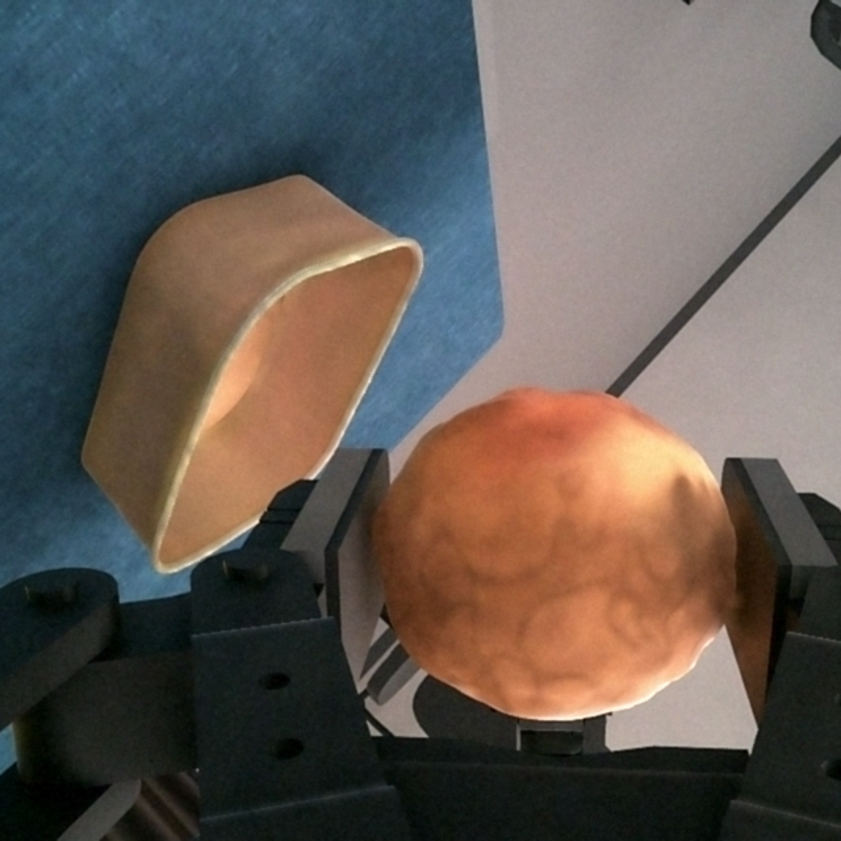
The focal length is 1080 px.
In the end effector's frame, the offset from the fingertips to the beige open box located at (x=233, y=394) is 6.0 inches left, 3.6 inches down and 13.8 inches forward.
